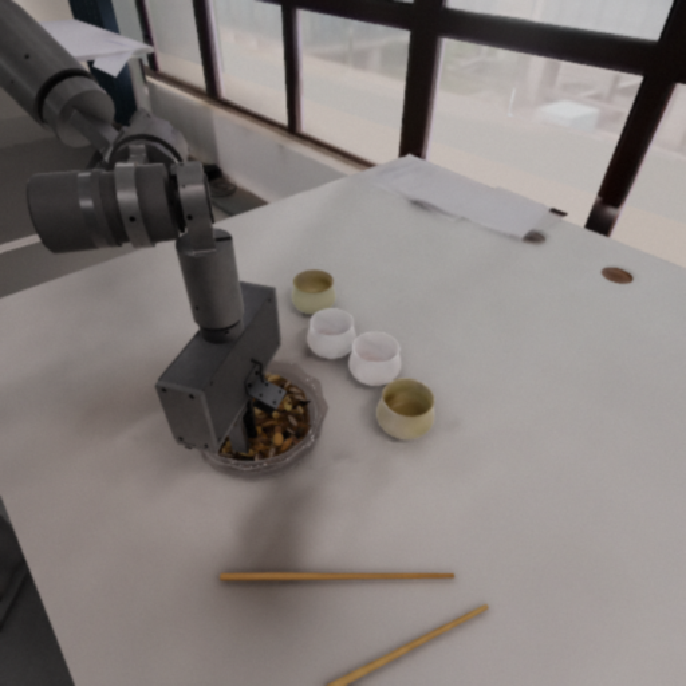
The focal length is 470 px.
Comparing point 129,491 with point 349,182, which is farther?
point 349,182

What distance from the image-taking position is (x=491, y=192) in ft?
3.967

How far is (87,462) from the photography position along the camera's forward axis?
1.954 feet

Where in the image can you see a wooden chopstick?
(252, 578)

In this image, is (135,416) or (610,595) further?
(135,416)

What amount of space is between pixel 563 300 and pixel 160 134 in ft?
2.385

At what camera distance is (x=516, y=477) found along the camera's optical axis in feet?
1.933

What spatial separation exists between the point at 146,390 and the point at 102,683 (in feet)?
1.187

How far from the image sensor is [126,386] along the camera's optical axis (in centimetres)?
69.4

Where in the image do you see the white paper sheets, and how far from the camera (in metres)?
[512,209], 1.143 metres

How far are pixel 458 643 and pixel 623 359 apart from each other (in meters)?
0.522

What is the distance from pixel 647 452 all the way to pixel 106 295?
89.5cm

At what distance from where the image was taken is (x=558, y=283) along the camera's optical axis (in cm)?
91.3

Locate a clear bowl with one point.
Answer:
(245, 472)

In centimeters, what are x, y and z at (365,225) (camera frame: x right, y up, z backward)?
(5.0, 26.7, -107.6)

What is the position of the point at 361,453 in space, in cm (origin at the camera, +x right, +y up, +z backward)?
(2.3, -14.3, -61.2)

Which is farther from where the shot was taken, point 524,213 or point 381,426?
point 524,213

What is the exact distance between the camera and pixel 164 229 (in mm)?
350

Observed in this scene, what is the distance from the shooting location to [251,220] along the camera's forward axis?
108.7cm

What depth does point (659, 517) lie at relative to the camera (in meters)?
0.552
